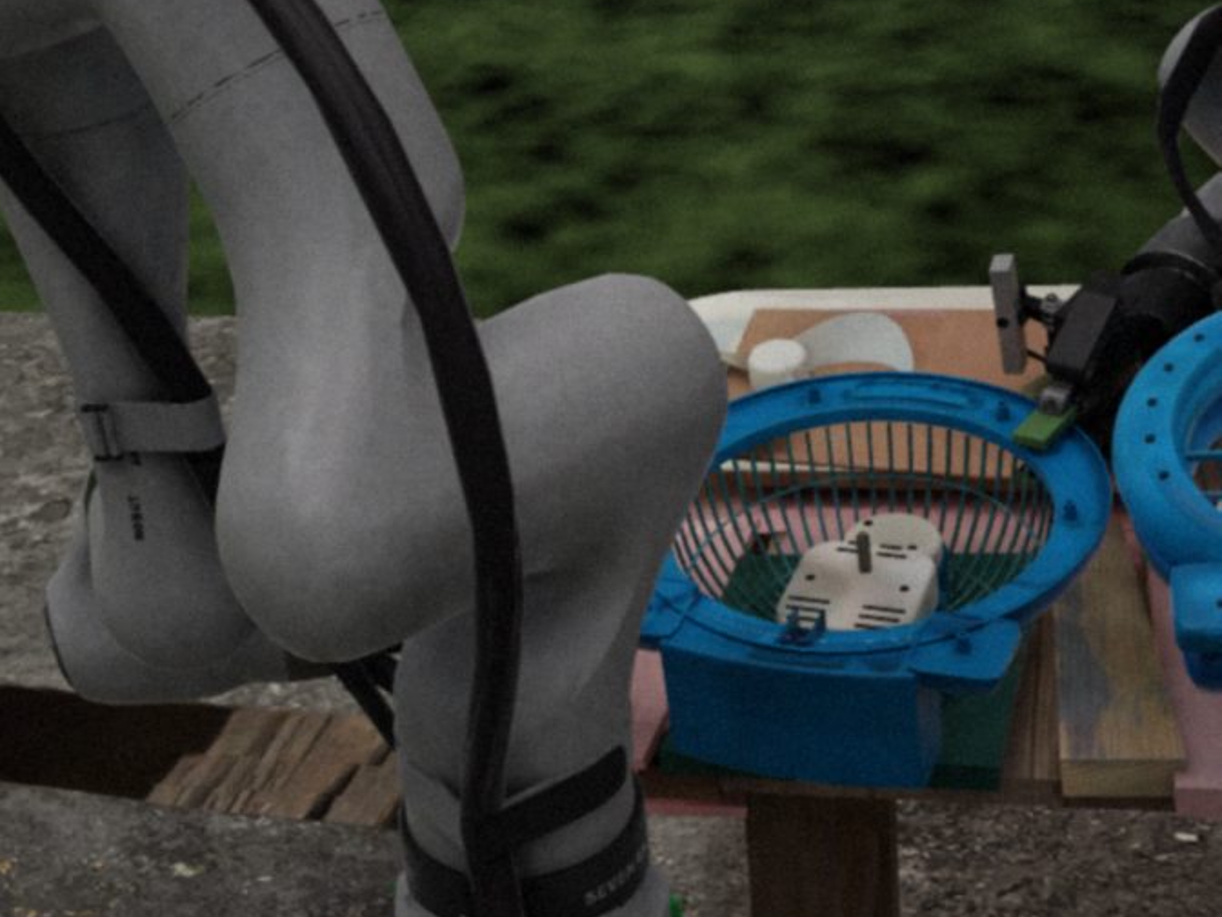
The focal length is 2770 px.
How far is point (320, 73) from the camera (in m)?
1.076
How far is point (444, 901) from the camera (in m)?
1.301
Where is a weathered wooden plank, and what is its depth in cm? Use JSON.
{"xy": [1131, 721], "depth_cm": 160.6}
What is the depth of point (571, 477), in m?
1.198
